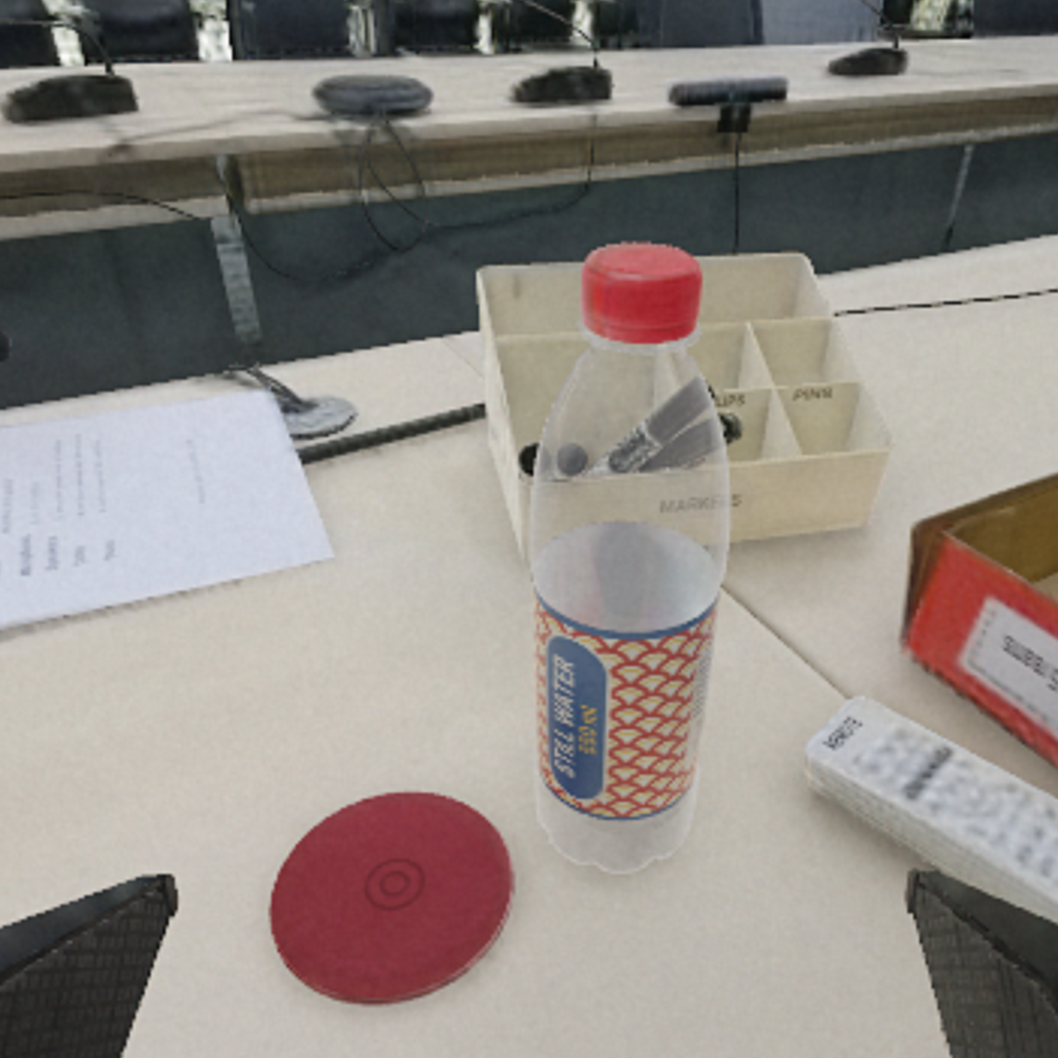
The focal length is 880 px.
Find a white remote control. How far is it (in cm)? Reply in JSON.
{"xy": [972, 800], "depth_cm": 34.7}
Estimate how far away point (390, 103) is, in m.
1.569
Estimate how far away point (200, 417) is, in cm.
60.4
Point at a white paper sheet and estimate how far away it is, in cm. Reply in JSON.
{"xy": [227, 492], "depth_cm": 53.8}
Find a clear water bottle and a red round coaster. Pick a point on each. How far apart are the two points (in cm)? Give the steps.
Clear water bottle: at (601, 746), depth ≈ 29.9 cm
Red round coaster: at (447, 887), depth ≈ 33.2 cm
Offset across the image ≈ 8.3 cm
Depth offset = 33.2 − 29.9 = 3.3 cm
Total distance = √(offset across the image² + depth offset²) = √(8.3² + 3.3²) = 8.9 cm
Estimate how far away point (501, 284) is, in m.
0.560
